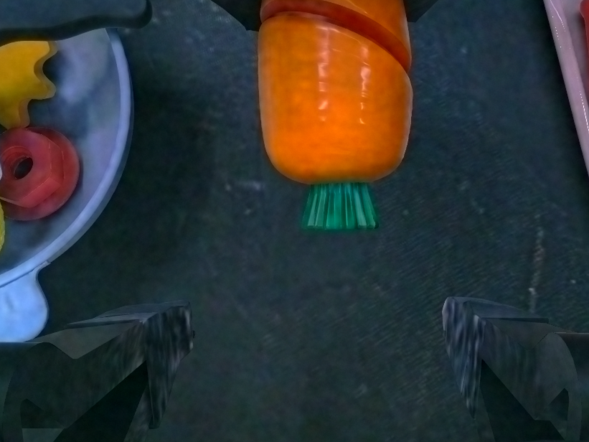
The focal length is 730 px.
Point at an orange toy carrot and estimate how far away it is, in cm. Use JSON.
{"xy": [314, 60], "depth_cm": 15.0}
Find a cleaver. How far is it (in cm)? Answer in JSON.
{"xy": [104, 8], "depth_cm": 21.3}
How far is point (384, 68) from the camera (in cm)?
15.2
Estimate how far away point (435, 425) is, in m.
0.287
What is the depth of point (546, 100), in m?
0.308
